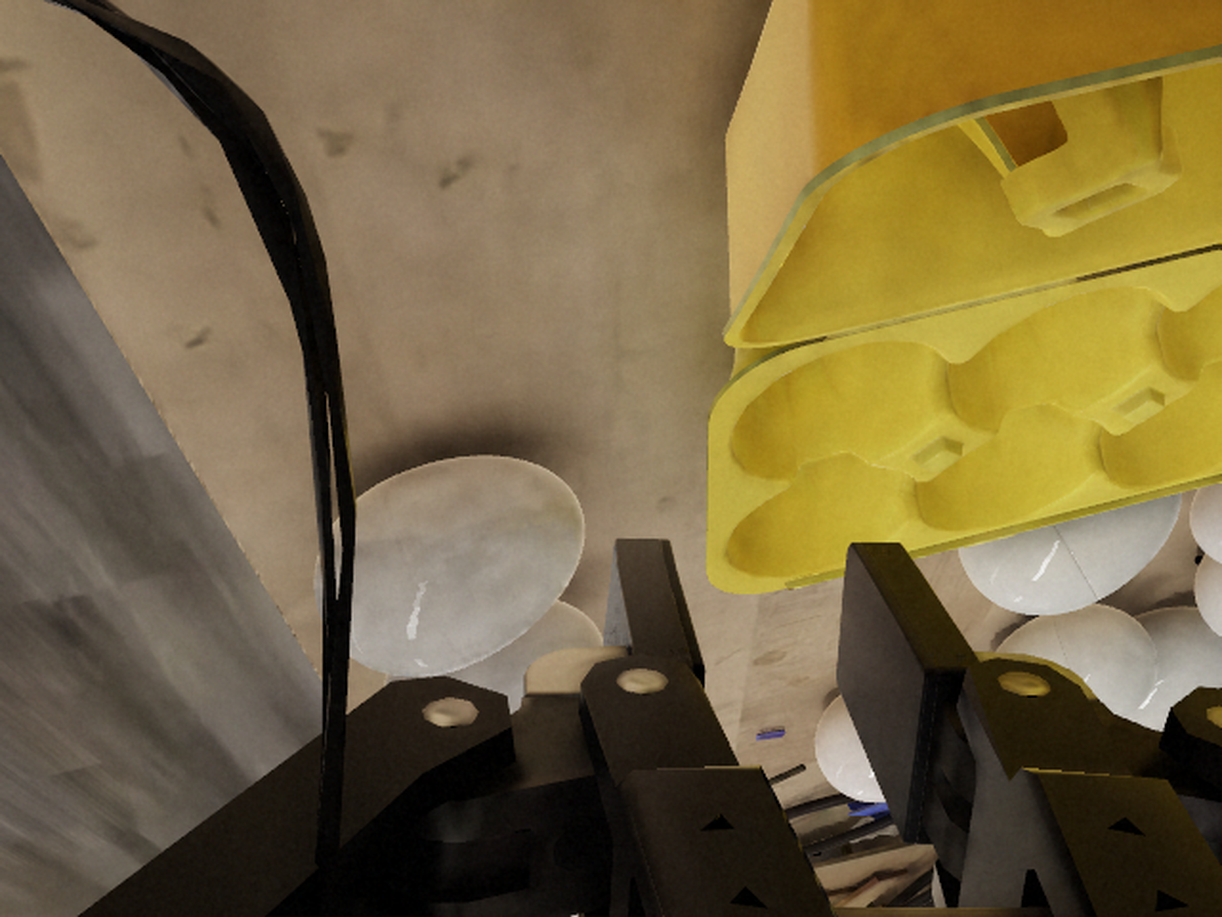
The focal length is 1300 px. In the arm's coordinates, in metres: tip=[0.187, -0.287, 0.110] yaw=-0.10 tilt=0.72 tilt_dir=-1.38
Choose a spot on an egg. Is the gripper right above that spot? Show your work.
Egg: at (463, 530)
Spot straight below the gripper: (587, 124)
Error right in the picture ≈ -0.030 m
Error up in the picture ≈ -0.081 m
Picture right, in the arm's axes = (cos(yaw), sin(yaw)) = (cos(-0.10), sin(-0.10)) = (0.995, -0.100)
Picture up, in the arm's axes = (-sin(yaw), cos(yaw)) = (0.100, 0.995)
Move = error right × picture right + error up × picture up = -0.030 × (0.995, -0.100) + (-0.081) × (0.100, 0.995) = (-0.038, -0.078) m
Target = tip + move = (0.187, -0.287) + (-0.038, -0.078) = (0.149, -0.365) m
Length of the move = √((-0.038)² + (-0.078)²) = 0.087 m
Lined up (within 0.02 m)? 0.087 ≥ 0.02, so no
